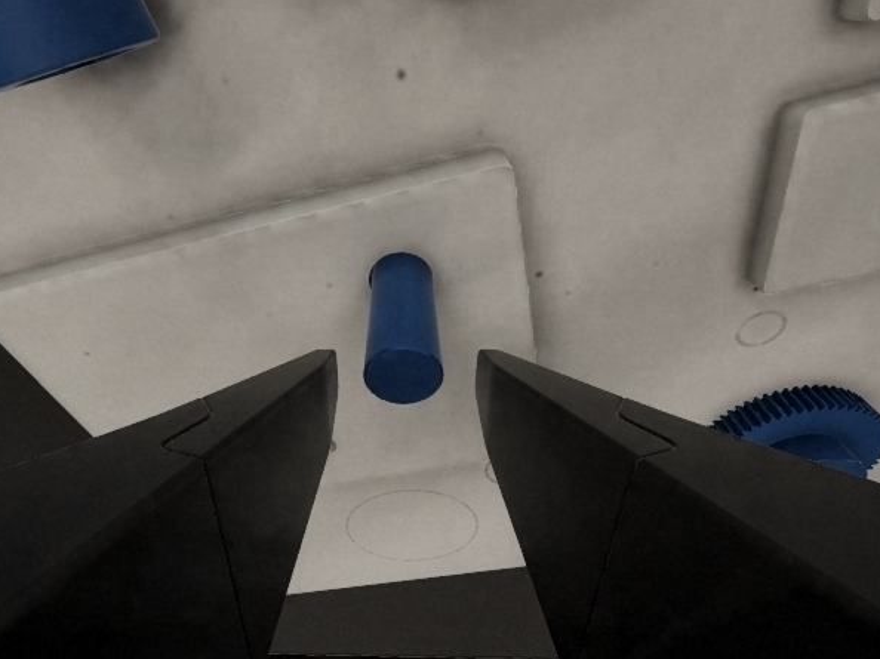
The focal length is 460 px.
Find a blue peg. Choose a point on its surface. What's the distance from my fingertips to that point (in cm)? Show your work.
Where the fingertips would meet: pixel (406, 365), depth ≈ 9.6 cm
Blue peg: pixel (408, 279), depth ≈ 10.7 cm
Ahead = object depth - fingertip depth = 10.7 - 9.6 = 1.1 cm
Right of the fingertips ≈ 0.1 cm
Down from the fingertips ≈ -1.9 cm
Distance = sqrt(ahead^2 + right^2 + down^2) = sqrt(1.1^2 + 0.1^2 + (-1.9)^2) = 2.2 cm
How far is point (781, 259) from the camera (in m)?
0.122
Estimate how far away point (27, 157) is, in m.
0.116
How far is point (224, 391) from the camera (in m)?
0.062
